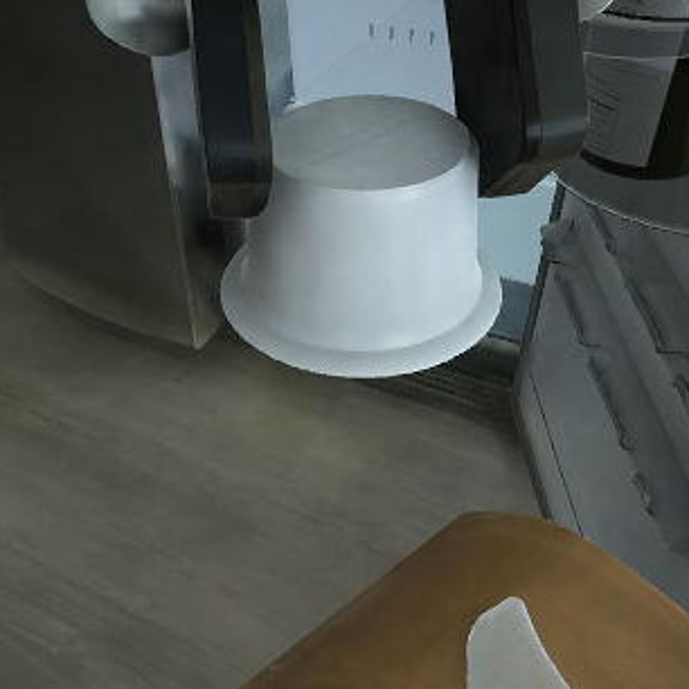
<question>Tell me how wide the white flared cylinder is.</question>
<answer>28 millimetres</answer>
